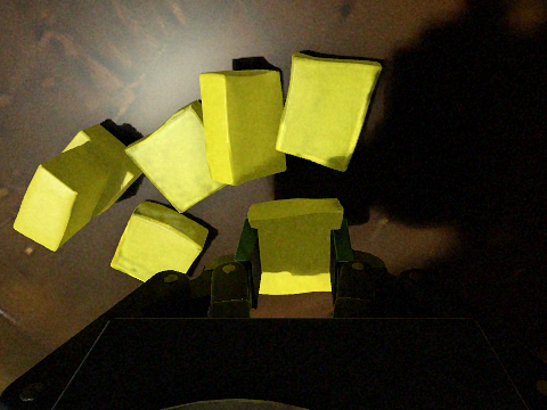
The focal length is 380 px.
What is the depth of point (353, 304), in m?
0.11
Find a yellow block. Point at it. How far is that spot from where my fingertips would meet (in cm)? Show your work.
Where the fingertips would meet: pixel (295, 237), depth ≈ 18.1 cm
Yellow block: pixel (303, 248), depth ≈ 16.9 cm
Ahead = object depth - fingertip depth = 16.9 - 18.1 = -1.2 cm
Right of the fingertips ≈ 0.4 cm
Down from the fingertips ≈ 0.4 cm
Total distance = √(ahead² + right² + down²) = √((-1.2)² + 0.4² + 0.4²) = 1.3 cm
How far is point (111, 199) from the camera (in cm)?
20.5
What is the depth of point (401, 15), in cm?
18.3
